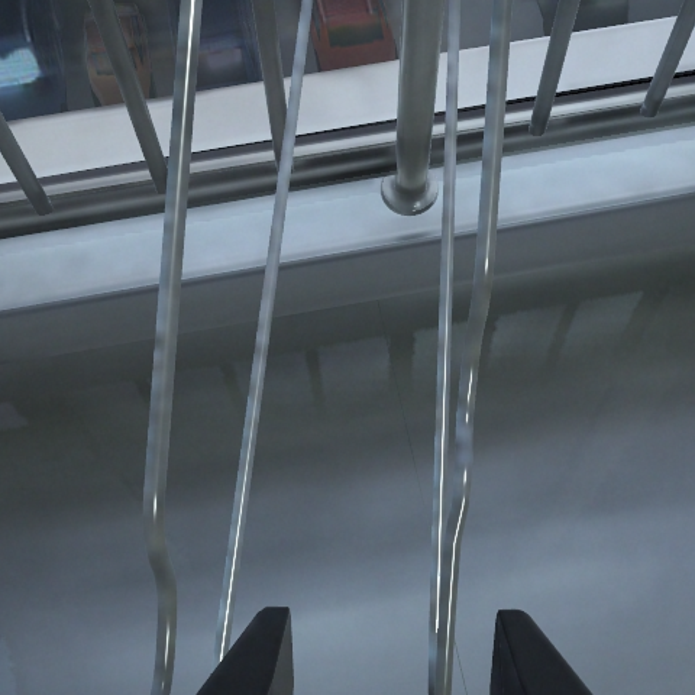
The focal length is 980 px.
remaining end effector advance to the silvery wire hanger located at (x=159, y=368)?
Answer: approx. 23 mm
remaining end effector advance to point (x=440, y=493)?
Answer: approx. 79 mm
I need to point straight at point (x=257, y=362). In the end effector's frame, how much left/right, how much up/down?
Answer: 27 mm left, 15 mm down
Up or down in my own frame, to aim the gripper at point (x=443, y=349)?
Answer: down
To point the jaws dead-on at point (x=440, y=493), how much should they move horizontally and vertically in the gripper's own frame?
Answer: 11 mm right, 37 mm down
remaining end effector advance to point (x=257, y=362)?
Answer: approx. 93 mm
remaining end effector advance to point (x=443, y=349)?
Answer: approx. 101 mm
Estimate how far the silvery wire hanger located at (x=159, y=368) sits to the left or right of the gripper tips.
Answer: 28 mm left
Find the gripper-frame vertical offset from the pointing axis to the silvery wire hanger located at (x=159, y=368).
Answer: 23 mm up
